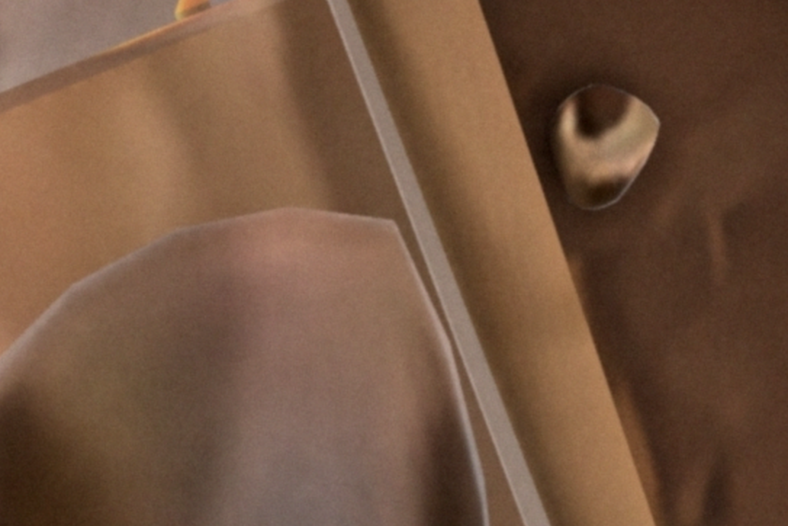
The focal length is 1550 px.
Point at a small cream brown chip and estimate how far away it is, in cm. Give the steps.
Pixel: (597, 138)
Edges: (568, 200), (623, 91)
Size in pixels = sqrt((623 - 568)^2 + (200 - 91)^2) = 122 px
Physical size ≈ 3.0 cm
Distance from the camera = focal length * physical size / size in pixels = 1550 * 3.0 / 122 = 38.1 cm
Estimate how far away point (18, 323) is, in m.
0.161
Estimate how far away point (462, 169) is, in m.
0.318
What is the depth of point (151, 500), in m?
0.087
